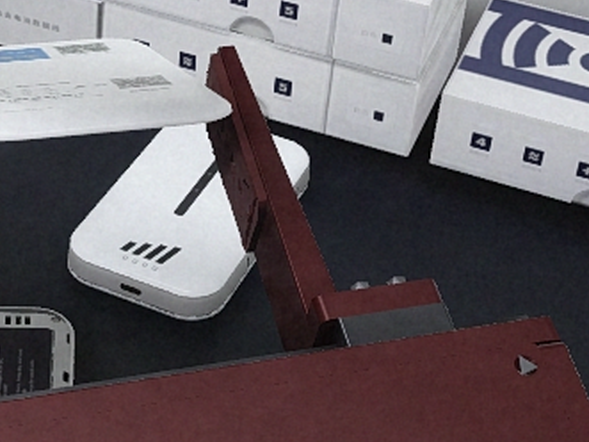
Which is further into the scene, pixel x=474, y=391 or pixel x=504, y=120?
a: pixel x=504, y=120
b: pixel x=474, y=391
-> a
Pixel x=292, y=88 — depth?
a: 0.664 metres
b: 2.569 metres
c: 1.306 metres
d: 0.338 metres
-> a
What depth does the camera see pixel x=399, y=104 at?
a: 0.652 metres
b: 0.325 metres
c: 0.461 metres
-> a
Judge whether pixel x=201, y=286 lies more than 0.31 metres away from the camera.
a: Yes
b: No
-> a
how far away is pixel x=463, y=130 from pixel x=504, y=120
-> 0.018 metres
